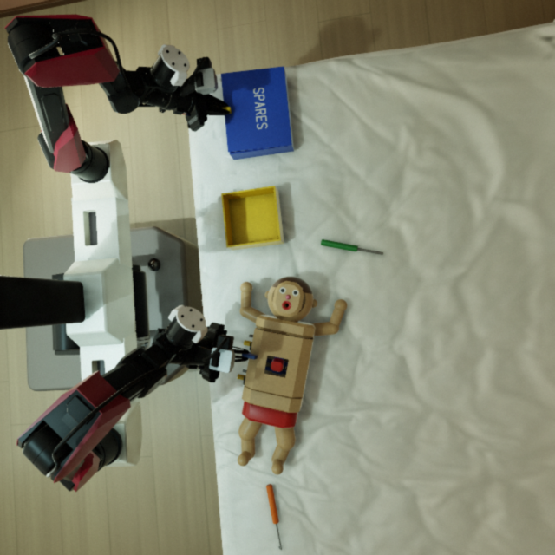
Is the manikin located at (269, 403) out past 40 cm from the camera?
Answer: yep
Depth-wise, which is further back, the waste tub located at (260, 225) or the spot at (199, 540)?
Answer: the spot at (199, 540)
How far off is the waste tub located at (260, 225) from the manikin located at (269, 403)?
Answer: 41.5 cm
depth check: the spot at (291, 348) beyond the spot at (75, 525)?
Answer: nope
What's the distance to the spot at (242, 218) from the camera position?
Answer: 108.1 cm
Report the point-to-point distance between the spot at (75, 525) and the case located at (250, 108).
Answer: 168.3 cm
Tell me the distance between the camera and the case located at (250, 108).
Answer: 104.2 cm
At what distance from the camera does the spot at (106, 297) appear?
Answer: 106.9 cm
